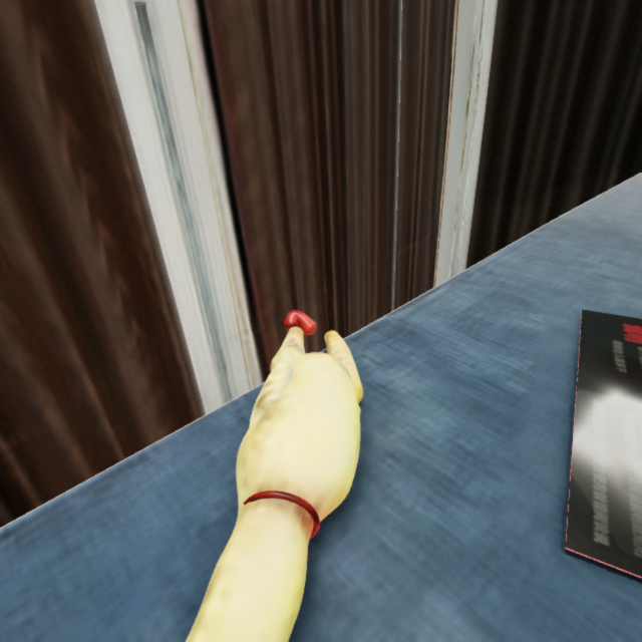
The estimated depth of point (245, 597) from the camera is 3.3 inches.
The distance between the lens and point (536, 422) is 5.9 inches.
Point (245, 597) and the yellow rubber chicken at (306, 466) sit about 1.2 inches from each other.
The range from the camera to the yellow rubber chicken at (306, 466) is 4.2 inches.
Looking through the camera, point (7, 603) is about 4.2 inches away.
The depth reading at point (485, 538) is 4.5 inches.
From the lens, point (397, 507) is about 4.9 inches away.
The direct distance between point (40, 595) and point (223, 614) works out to 2.4 inches.
